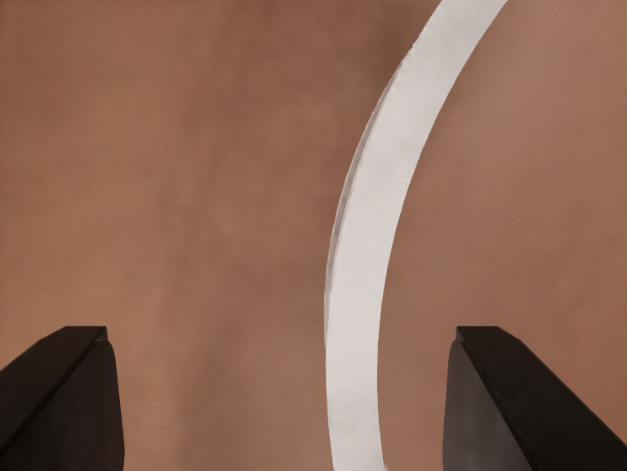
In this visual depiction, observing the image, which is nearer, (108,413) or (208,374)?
(108,413)

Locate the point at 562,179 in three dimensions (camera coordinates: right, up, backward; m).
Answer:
(0.101, 0.023, -0.224)

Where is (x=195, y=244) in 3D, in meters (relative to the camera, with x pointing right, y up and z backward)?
(-0.049, -0.004, -0.227)

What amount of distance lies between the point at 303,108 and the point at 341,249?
6.49 inches

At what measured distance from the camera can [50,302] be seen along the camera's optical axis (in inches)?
9.04

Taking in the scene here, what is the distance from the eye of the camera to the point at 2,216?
0.228 meters

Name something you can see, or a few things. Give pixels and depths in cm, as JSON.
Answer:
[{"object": "white curved band", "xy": [356, 341], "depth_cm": 6.8}]

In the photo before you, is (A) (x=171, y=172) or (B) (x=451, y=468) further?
(A) (x=171, y=172)

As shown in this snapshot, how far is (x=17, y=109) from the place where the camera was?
22.5 centimetres

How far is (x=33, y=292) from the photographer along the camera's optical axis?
22.9cm

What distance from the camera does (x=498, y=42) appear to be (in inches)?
8.69

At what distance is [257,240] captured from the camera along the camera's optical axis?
22.7cm

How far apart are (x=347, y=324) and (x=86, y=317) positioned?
0.191 meters

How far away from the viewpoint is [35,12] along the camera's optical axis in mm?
222

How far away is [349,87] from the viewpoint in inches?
8.76

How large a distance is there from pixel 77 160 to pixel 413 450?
0.183m

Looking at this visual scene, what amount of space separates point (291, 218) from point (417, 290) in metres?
0.060
